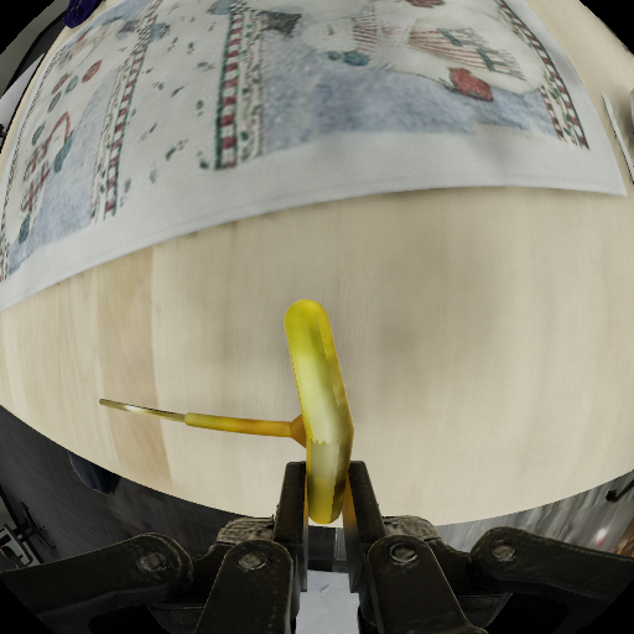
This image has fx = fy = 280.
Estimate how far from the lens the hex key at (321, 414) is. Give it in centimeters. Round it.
7 cm

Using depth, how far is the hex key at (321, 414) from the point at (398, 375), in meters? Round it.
0.05 m

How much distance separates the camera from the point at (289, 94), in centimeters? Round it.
10 cm

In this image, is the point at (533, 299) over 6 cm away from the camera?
Yes

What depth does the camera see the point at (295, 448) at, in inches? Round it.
4 in

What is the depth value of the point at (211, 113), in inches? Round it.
4 in

